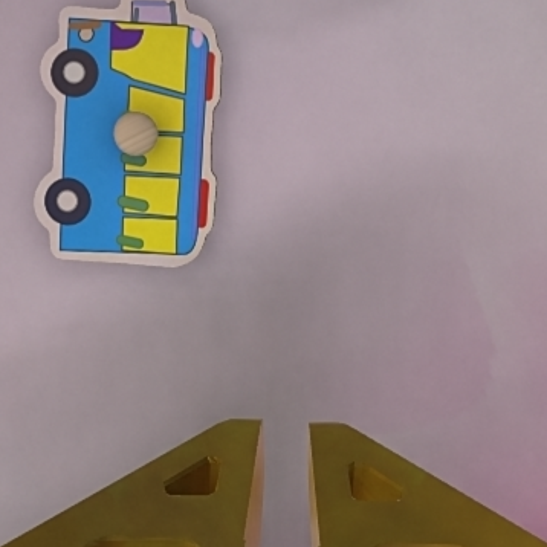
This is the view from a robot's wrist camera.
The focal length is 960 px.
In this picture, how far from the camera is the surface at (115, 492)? 9.6cm
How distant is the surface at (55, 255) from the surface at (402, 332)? 10.9cm
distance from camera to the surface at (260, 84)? 28.7cm
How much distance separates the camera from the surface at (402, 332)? 29.8cm
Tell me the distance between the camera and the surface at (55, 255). 29.4cm
